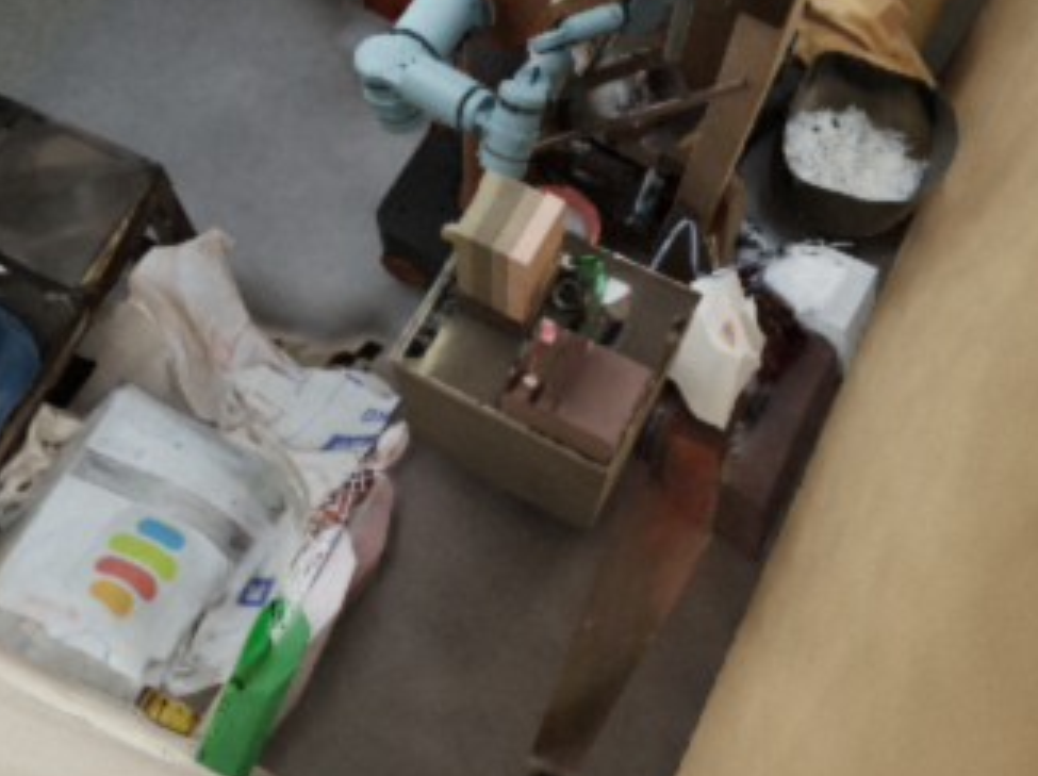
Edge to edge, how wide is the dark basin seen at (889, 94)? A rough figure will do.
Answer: About 0.4 m.
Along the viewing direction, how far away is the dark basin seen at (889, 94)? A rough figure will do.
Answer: The dark basin seen at (889, 94) sits about 2.3 m away.
